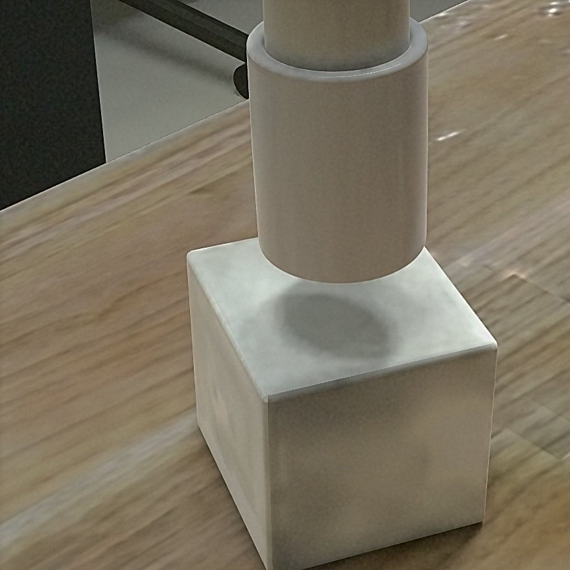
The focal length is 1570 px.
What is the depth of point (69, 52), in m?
0.751
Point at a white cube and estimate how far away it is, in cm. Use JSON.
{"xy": [324, 444], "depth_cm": 31.6}
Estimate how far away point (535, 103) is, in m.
0.500
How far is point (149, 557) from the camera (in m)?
0.339
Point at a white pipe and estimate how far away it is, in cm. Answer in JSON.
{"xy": [310, 196], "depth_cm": 29.1}
